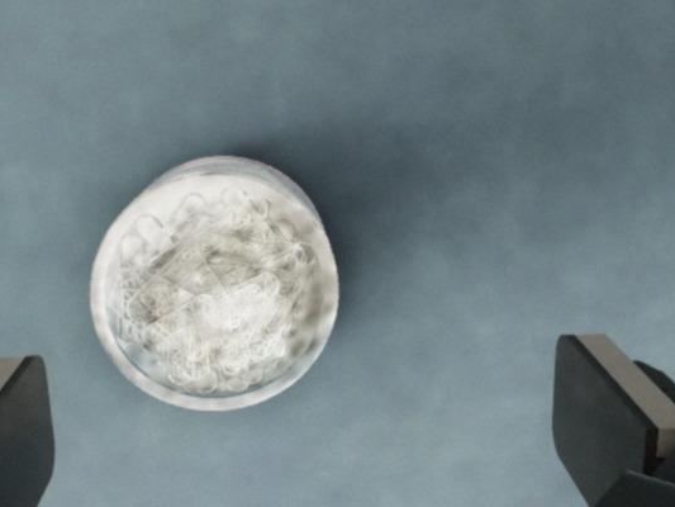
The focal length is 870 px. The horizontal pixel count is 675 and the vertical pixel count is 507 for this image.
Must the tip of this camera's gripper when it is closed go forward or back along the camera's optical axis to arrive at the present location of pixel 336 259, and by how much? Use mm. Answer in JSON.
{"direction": "forward", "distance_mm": 95}

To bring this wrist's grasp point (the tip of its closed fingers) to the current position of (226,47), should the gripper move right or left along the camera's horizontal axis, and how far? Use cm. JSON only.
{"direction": "left", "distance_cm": 2.4}

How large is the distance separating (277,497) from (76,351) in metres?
0.07

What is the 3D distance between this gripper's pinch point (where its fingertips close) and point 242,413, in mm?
110

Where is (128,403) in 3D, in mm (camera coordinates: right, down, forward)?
(-61, 44, 254)

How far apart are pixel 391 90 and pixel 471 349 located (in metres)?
0.08

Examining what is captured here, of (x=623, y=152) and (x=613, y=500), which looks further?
(x=623, y=152)

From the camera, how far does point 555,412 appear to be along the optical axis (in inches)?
5.87

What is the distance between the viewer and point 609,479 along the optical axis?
12.4cm

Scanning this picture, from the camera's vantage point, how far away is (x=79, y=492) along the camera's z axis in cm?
26.0

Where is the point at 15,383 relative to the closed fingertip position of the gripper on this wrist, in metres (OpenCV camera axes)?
(-0.042, -0.004, -0.025)

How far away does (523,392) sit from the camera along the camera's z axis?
262 mm

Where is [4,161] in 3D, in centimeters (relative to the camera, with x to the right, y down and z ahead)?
(-9.0, -2.5, 23.4)

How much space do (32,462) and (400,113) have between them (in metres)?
0.14

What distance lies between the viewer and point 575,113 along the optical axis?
0.24 meters

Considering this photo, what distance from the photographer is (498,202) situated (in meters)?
0.25

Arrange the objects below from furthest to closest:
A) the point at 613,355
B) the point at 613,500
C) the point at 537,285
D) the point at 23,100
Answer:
the point at 537,285, the point at 23,100, the point at 613,355, the point at 613,500

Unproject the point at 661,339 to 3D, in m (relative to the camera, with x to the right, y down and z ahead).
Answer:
(0.096, 0.025, 0.260)

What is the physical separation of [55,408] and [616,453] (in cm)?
18.0

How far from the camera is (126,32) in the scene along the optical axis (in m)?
0.23

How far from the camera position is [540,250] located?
251 mm

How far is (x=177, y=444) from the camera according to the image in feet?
0.85

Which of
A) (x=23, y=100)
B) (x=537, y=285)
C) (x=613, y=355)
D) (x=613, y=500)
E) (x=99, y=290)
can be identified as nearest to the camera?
(x=613, y=500)

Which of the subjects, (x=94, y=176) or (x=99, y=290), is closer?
(x=99, y=290)

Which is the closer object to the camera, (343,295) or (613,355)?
(613,355)

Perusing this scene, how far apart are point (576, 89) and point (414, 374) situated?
0.306 feet
